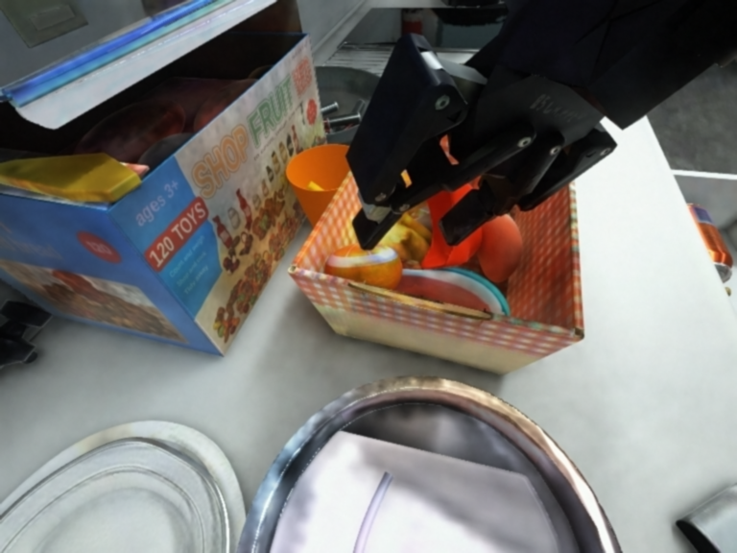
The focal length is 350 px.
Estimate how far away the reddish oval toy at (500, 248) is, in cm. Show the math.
True size ≈ 4.1 cm
Edge pixels: (478, 256), (522, 241)
Size in pixels = sqrt((522 - 478)^2 + (256 - 241)^2) = 46 px
Depth = focal length * true size / size in pixels = 350 * 4.1 / 46 = 31.2 cm
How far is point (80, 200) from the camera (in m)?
0.183
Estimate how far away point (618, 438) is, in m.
0.239
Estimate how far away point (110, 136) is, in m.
0.265
